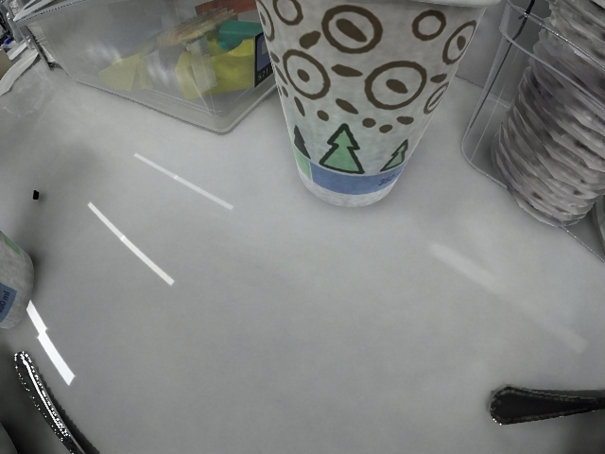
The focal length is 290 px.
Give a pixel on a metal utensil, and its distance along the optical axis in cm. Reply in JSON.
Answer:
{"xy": [506, 407], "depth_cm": 9.6}

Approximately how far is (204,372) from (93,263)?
95mm

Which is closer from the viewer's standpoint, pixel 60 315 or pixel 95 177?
pixel 60 315

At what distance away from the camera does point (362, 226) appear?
0.485 feet

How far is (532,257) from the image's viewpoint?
0.134 meters

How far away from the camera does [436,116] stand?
0.187 metres

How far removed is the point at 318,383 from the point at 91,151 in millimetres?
231

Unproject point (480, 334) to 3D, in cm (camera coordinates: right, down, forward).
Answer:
(8.6, 5.2, 11.8)

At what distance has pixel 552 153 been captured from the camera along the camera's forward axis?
11.2cm

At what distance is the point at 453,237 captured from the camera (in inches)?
5.61

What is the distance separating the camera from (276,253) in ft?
0.468

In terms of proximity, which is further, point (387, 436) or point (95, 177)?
point (95, 177)

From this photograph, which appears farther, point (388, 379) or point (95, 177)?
point (95, 177)

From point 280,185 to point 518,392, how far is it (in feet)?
0.551

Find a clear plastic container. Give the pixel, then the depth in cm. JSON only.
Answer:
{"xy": [529, 106], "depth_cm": 10.7}

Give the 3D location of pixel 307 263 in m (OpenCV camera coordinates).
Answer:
(0.002, 0.017, 0.140)

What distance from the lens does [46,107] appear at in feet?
0.787

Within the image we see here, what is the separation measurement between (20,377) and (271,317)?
0.564ft

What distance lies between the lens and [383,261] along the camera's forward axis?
0.454ft
